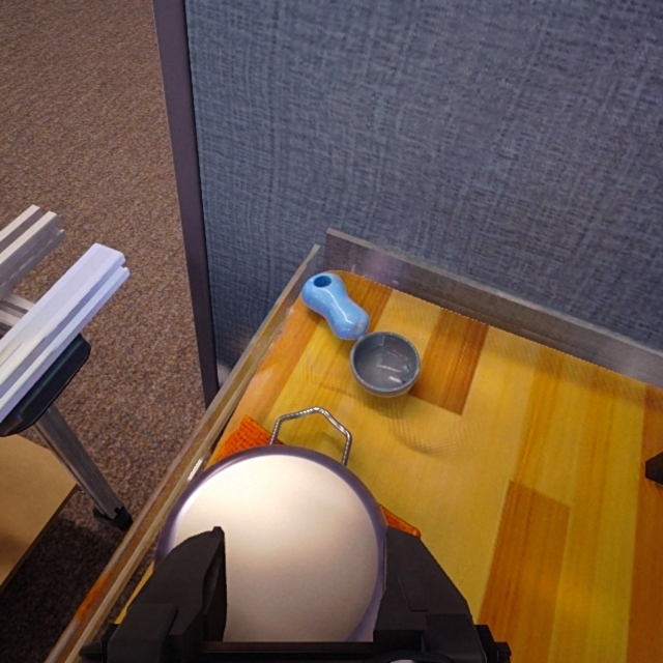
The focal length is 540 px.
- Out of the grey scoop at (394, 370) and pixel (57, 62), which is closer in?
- the grey scoop at (394, 370)
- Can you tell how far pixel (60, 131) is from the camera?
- 1220 millimetres
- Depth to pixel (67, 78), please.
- 1345 millimetres
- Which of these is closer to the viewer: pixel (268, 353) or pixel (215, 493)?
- pixel (215, 493)
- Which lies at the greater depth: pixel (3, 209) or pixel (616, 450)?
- pixel (3, 209)
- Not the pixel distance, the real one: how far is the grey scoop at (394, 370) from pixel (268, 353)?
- 67 millimetres
